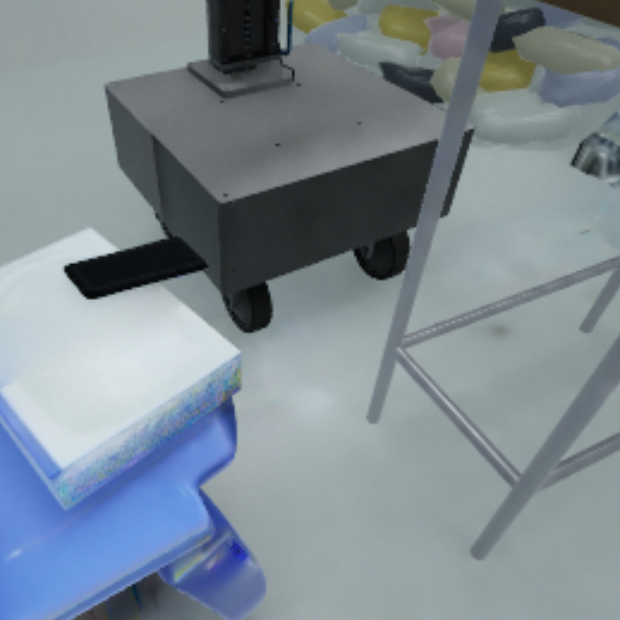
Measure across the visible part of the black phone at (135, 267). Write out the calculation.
True span ≈ 14.0 cm
Endpoints: (72, 284), (196, 251)
Span in pixels = sqrt((196 - 72)^2 + (284 - 251)^2) = 128 px
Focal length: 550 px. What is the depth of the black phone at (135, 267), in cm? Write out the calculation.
Depth = focal length * true span / span in pixels = 550 * 14.0 / 128 = 60.2 cm
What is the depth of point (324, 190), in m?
0.950
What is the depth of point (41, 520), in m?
0.481
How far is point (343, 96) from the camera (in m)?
1.147
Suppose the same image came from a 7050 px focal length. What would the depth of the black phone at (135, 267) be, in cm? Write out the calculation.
Depth = focal length * true span / span in pixels = 7050 * 14.0 / 128 = 771.1 cm
